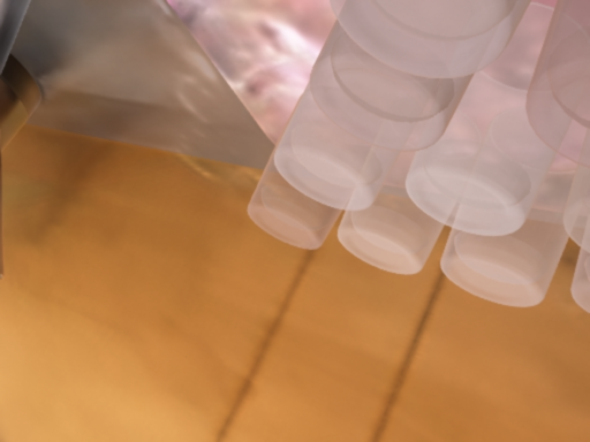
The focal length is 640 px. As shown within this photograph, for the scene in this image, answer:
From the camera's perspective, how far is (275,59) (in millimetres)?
388

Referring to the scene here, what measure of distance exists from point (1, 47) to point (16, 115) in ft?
0.968

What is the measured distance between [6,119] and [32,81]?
1.75 inches

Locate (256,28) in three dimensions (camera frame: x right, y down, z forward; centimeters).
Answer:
(-2.2, -11.2, 36.9)

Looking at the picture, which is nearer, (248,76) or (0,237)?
(248,76)

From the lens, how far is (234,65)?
1.321 ft

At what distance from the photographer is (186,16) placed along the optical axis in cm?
37.1

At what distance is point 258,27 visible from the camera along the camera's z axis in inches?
14.45

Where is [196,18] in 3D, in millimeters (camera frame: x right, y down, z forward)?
(-58, -119, 374)

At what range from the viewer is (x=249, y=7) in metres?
0.355

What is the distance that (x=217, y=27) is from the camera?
38.0 centimetres

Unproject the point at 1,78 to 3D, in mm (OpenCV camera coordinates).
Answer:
(-264, -128, 572)

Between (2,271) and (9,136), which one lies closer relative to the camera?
(2,271)

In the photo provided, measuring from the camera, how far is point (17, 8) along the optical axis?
0.338m

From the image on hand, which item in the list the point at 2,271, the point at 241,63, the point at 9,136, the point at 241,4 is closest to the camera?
the point at 241,4

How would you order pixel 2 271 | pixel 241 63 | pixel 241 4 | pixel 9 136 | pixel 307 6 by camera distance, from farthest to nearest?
pixel 9 136 → pixel 2 271 → pixel 241 63 → pixel 241 4 → pixel 307 6

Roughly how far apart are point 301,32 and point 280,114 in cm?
9.2

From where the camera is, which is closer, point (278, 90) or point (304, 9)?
point (304, 9)

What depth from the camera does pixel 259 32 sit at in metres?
0.372

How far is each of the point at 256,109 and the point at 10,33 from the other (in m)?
0.159

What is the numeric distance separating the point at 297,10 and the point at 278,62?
0.055 m

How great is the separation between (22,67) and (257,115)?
0.280 metres

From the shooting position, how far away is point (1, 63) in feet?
1.106
